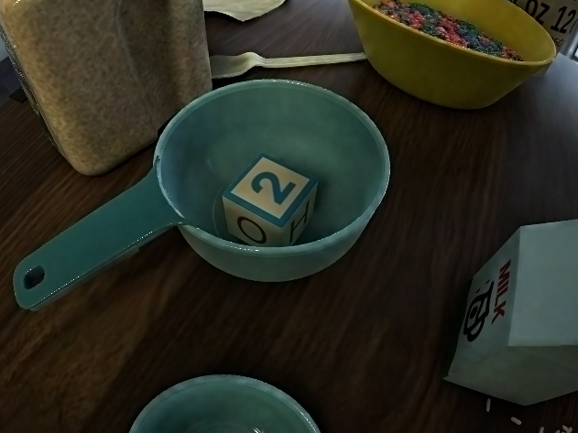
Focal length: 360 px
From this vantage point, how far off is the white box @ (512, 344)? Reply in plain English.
Roughly 95 millimeters from the viewpoint.
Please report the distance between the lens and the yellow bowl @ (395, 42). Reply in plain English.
Its depth is about 204 millimeters.
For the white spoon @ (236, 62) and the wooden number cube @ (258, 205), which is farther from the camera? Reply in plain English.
Probably the white spoon.
